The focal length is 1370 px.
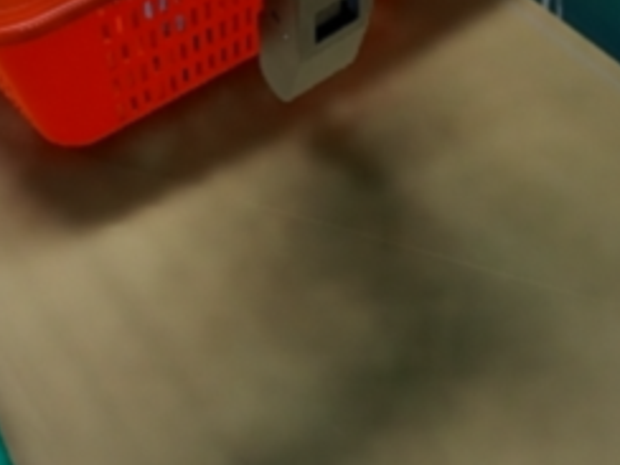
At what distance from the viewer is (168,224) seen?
0.568 meters

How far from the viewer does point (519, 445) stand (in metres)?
0.478

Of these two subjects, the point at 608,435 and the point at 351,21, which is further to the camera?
the point at 351,21

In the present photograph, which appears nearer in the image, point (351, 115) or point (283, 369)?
point (283, 369)

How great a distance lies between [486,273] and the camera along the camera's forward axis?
532 millimetres

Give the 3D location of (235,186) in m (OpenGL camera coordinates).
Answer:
(-0.032, 0.019, -0.579)

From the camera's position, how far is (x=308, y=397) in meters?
0.500

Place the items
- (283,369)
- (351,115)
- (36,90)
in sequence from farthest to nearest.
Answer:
(351,115)
(36,90)
(283,369)

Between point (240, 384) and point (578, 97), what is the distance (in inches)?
7.90

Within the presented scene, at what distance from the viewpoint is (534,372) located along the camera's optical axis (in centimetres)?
49.8

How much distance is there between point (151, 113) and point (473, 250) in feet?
0.549

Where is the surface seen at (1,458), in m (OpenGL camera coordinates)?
(-0.107, -0.078, -0.471)

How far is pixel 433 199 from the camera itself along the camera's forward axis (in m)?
0.562

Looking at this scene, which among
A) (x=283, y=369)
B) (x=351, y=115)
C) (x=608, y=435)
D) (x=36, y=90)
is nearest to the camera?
(x=608, y=435)

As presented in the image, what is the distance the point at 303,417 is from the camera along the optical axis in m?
0.494

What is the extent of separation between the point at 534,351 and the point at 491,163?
0.099 m

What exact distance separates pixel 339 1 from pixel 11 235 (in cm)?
17.3

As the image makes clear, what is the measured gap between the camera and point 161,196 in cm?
58.0

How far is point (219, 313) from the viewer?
53.1 centimetres

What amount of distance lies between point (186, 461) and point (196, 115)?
0.185 metres

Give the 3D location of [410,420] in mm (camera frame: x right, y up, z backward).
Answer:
(35, -66, -489)
